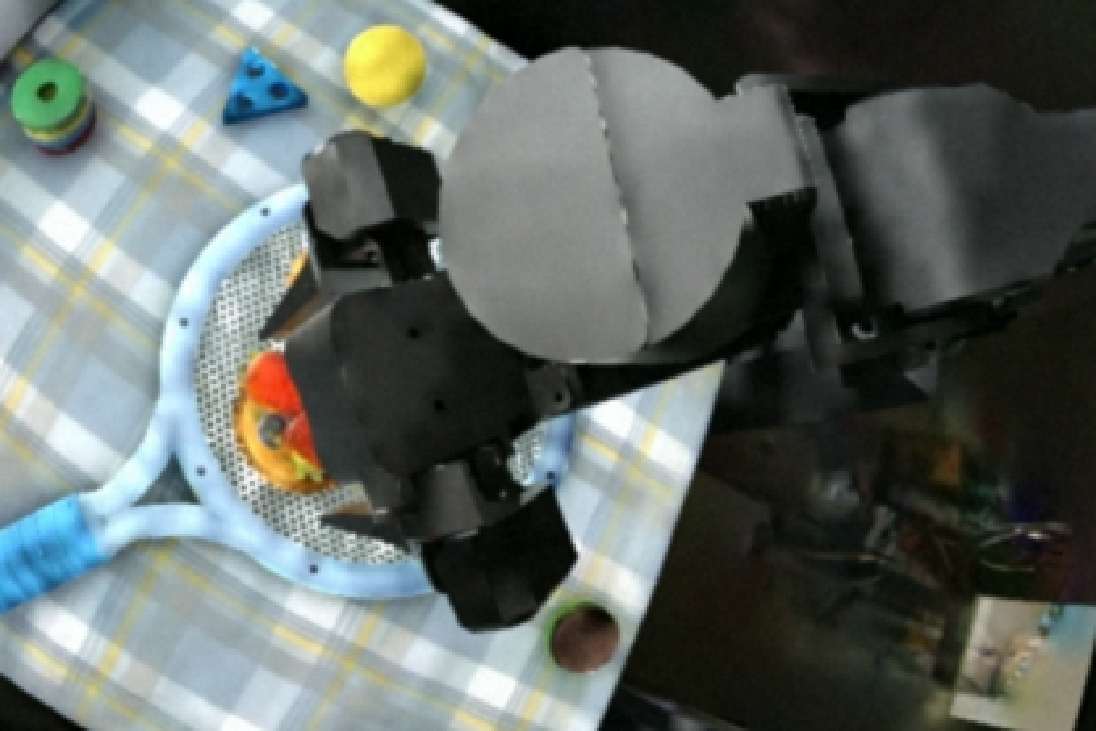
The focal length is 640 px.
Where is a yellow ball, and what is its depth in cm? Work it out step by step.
Pixel: (371, 59)
Endpoints: (344, 67), (425, 67)
Apparent size = 425 − 344 = 81 px
Actual size ≈ 4.7 cm
Distance from the camera = focal length × actual size ÷ apparent size = 640 × 4.7 ÷ 81 = 37.1 cm
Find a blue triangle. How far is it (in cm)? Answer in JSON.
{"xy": [243, 114], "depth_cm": 33.8}
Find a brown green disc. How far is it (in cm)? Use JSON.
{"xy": [587, 648], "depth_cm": 32.3}
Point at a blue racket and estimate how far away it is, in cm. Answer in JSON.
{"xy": [177, 427], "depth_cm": 27.3}
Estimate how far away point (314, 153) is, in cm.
22.3
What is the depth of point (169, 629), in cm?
25.6
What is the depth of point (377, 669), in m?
0.29
